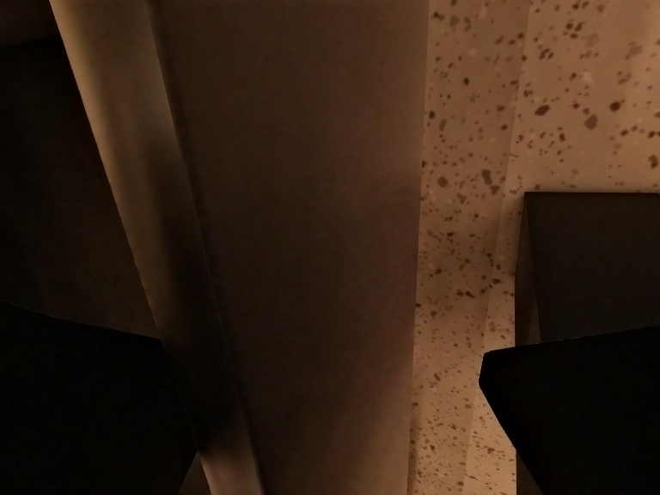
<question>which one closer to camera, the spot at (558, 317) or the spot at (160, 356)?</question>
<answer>The spot at (160, 356).</answer>
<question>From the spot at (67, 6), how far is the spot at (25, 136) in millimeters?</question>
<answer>314 millimetres.</answer>
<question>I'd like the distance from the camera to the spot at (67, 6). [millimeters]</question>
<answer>41 millimetres.</answer>
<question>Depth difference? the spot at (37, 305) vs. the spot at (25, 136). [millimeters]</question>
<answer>128 millimetres.</answer>
